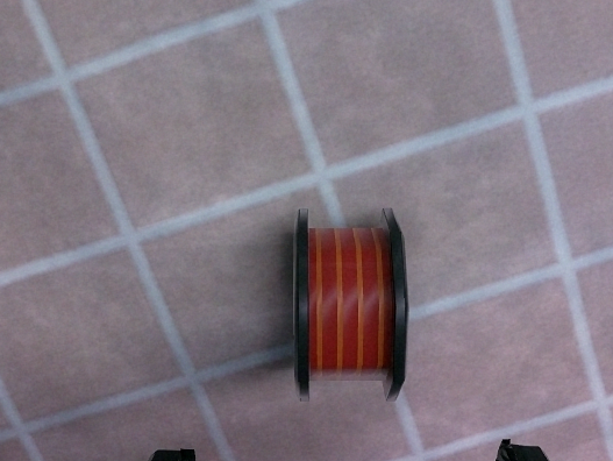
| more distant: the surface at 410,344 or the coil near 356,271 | The surface at 410,344 |
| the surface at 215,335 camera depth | 184 mm |
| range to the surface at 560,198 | 173 mm |
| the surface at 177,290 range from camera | 180 mm |
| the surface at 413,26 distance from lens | 160 mm |
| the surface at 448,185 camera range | 172 mm |
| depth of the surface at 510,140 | 168 mm |
